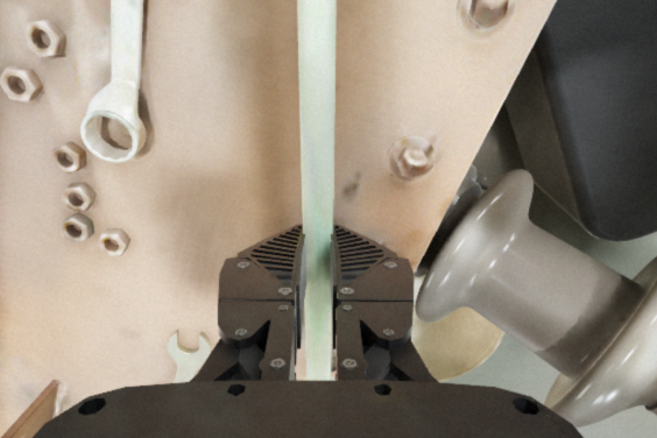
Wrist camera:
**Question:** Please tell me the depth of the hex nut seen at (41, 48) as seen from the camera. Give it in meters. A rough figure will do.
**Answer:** 0.19m

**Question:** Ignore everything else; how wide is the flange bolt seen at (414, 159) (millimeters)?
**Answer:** 14mm

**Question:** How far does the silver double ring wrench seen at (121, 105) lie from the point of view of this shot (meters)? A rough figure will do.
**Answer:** 0.19m

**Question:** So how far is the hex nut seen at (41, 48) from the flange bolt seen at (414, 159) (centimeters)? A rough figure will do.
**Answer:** 18cm

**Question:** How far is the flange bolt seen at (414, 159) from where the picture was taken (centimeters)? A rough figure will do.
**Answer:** 21cm

